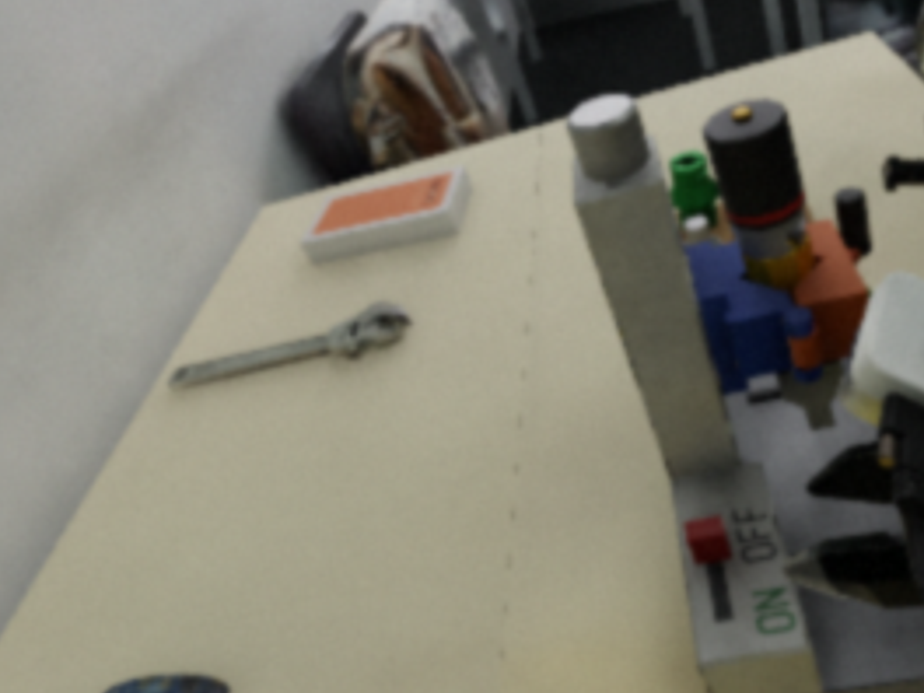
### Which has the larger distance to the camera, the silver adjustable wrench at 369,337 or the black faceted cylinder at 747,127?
The silver adjustable wrench is farther.

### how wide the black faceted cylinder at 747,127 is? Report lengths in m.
Looks like 0.034 m.

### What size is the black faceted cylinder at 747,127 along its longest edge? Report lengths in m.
0.069 m.

